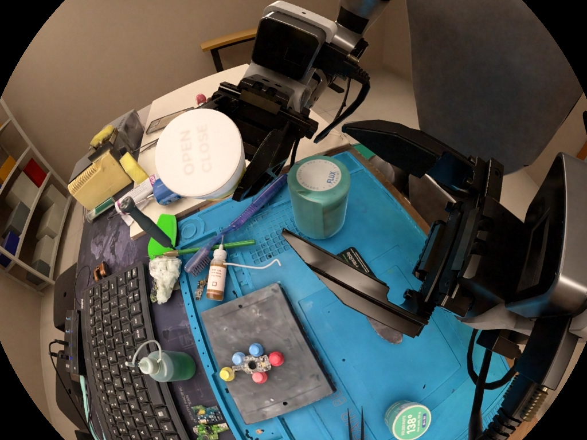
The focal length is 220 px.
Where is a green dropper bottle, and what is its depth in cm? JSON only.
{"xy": [177, 361], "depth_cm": 15.6}
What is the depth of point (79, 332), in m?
0.184
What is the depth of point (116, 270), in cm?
25.7
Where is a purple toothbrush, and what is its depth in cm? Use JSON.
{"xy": [199, 258], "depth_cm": 23.3}
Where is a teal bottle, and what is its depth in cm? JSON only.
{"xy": [328, 192], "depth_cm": 19.3}
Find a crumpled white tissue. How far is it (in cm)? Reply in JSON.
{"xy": [167, 274], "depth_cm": 22.0}
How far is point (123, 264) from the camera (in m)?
0.262
